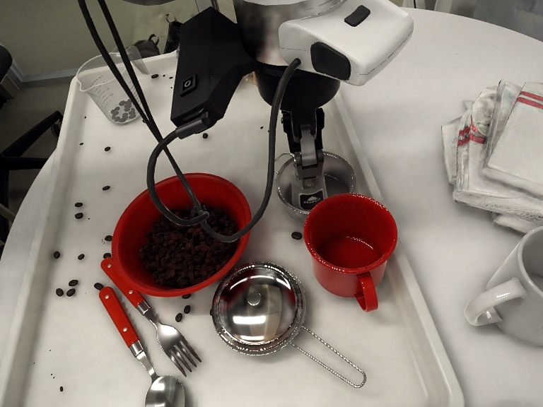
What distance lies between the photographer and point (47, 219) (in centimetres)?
51.4

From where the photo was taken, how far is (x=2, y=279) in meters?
0.503

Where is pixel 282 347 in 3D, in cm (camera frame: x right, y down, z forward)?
(1.1, 14.1, 37.2)

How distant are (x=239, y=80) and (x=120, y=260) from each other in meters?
0.248

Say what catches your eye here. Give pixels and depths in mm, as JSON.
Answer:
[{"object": "spoon", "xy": [169, 395], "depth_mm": 384}, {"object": "red mug", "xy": [363, 224], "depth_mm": 430}, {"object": "red bowl", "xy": [144, 214], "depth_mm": 477}]

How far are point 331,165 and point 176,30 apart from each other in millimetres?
1539

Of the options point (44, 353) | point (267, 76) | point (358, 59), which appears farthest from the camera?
point (44, 353)

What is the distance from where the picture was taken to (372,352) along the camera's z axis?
384 millimetres

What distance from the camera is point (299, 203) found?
1.554 feet

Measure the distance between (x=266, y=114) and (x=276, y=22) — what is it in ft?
1.156

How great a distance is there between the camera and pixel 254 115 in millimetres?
610

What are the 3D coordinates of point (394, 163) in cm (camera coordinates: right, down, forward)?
(16.9, -5.5, 52.3)

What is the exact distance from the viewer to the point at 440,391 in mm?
344

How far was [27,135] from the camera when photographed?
161.7cm

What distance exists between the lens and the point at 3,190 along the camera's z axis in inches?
57.57

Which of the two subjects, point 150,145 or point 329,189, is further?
point 150,145

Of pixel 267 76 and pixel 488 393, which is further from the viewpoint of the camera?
pixel 488 393

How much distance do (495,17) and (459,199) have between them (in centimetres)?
111.7
